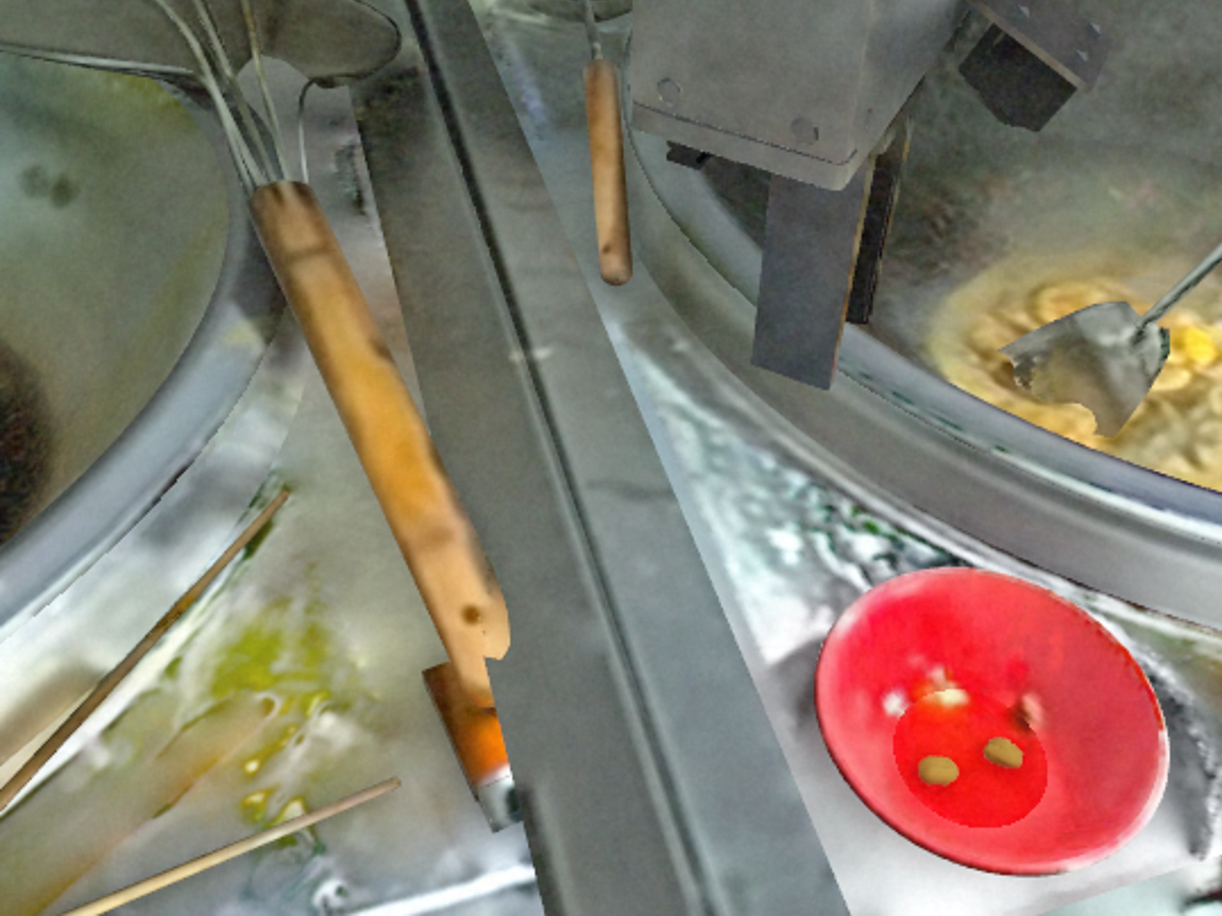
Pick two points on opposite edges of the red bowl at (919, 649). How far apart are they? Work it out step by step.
Physical span ≈ 14.5 cm
Edges: (825, 638), (1158, 805)
Span in pixels = √((1158 − 825)² + (805 − 638)²) = 373 px
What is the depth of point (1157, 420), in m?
0.96
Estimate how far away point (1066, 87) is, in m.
0.27
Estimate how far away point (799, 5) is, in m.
0.20
